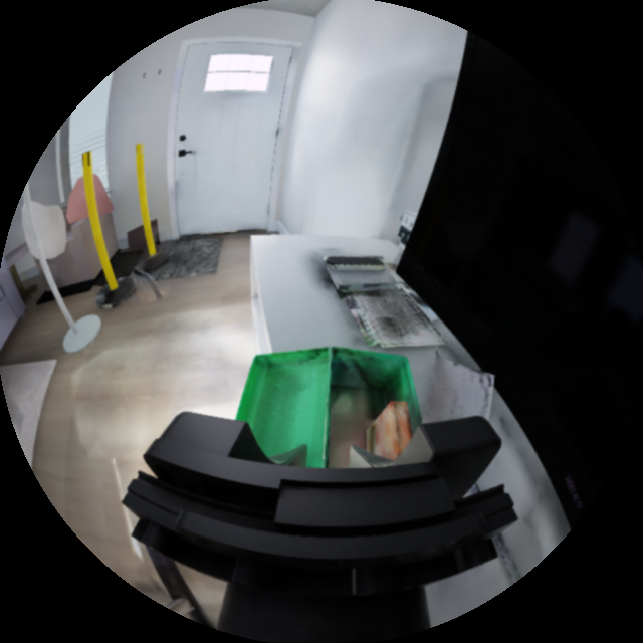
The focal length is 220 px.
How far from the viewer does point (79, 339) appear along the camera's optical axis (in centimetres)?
76.6

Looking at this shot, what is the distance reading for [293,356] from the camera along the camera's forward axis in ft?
0.732

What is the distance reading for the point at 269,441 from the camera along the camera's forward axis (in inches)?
6.49

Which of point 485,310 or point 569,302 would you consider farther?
point 485,310

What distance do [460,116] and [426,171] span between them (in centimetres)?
35.4

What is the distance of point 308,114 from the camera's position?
3.818 ft

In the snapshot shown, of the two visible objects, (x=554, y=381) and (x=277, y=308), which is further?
(x=277, y=308)

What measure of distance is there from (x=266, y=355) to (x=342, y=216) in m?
0.972

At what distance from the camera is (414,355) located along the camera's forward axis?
31.2 cm

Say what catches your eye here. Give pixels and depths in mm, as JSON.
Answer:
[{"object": "yellow pole", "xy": [108, 298], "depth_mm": 1023}, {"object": "magazine", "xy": [358, 311], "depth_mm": 361}, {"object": "printed paper", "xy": [403, 324], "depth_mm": 356}]

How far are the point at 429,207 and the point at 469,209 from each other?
0.078 m

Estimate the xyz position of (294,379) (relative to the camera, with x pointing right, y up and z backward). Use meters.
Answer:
(-0.026, -0.056, -0.210)

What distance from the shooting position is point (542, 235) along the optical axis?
150 millimetres

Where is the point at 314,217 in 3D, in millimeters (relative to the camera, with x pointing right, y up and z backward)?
(-42, 663, -1326)

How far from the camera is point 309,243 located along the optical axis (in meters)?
0.559

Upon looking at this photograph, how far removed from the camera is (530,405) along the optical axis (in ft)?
0.567

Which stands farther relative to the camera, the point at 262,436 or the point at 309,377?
the point at 309,377

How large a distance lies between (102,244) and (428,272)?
1.710 metres
